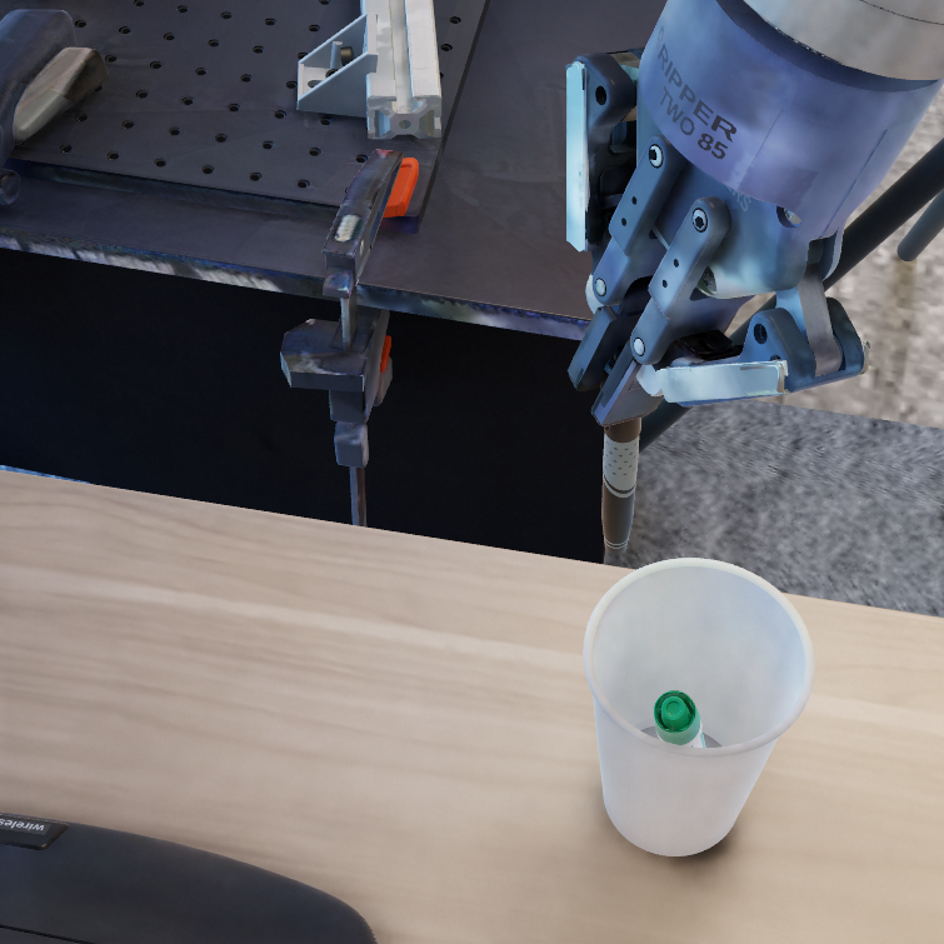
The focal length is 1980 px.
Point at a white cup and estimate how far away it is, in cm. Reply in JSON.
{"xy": [685, 639], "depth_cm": 81.8}
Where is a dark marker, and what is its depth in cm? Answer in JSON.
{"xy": [617, 537], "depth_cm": 70.7}
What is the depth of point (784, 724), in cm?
74.2
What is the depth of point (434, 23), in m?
1.095
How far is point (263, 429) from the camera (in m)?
1.169
